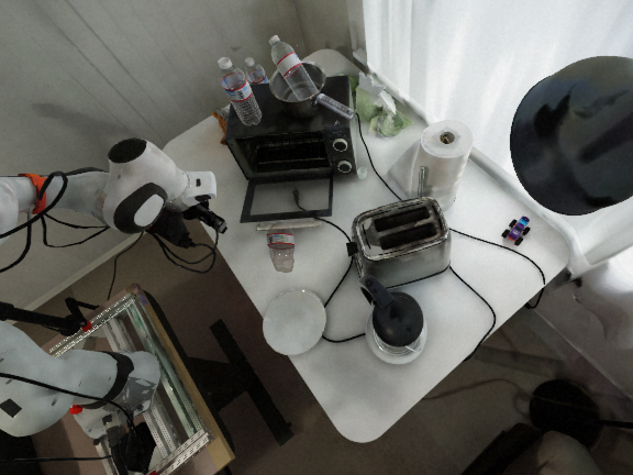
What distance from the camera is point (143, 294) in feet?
3.80

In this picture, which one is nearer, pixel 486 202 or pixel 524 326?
pixel 486 202

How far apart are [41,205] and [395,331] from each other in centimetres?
68.0

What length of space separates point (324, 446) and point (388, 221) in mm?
1126

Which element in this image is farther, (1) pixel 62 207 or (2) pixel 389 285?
(2) pixel 389 285

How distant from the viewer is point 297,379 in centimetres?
160.3

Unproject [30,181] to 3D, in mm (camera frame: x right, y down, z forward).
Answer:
(-479, -94, 645)

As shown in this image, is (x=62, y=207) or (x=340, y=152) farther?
(x=340, y=152)

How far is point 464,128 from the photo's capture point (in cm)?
76.5

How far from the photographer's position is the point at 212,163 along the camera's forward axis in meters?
1.25

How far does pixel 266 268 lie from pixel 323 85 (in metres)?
0.54

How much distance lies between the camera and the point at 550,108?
1.275 ft

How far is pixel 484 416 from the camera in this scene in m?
1.37

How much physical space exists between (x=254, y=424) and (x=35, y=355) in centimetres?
111.1

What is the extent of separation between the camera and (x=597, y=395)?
130.0 cm

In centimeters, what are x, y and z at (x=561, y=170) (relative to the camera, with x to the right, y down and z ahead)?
(30.2, -8.2, 38.8)

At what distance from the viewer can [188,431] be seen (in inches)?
35.81
